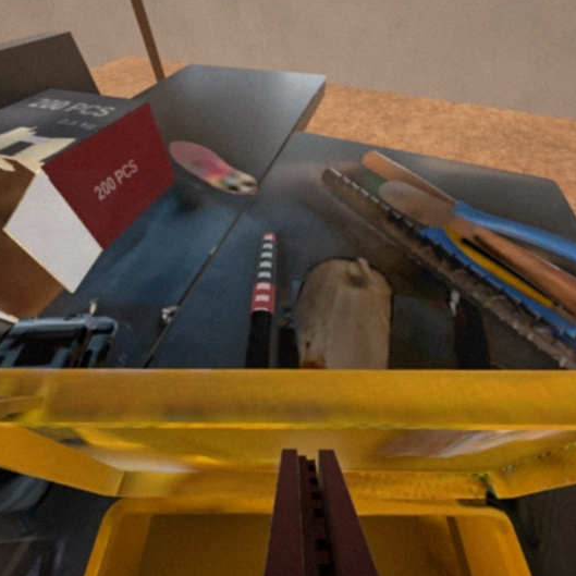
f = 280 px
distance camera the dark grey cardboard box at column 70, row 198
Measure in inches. 9
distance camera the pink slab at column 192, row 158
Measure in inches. 14
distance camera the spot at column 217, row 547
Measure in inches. 6
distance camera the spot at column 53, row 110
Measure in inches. 10
